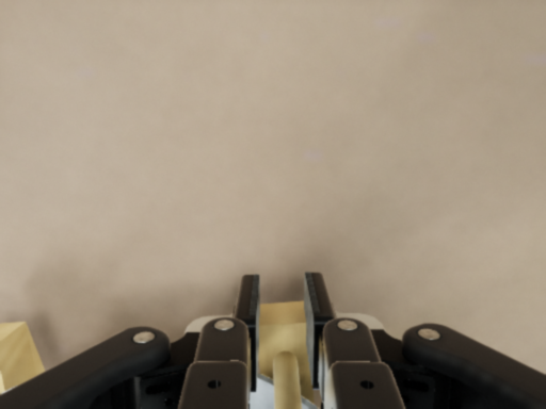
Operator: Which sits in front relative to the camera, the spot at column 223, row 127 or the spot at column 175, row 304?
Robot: the spot at column 223, row 127
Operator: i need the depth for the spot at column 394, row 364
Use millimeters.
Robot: 102 millimeters
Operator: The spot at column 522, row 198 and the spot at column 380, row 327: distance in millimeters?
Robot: 88 millimeters
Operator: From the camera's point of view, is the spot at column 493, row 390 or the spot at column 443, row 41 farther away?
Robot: the spot at column 443, row 41
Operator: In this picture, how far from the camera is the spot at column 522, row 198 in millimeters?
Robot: 166 millimeters
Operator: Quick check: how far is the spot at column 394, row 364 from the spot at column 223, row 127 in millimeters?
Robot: 92 millimeters
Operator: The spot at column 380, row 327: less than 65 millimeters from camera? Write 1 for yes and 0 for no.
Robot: 0
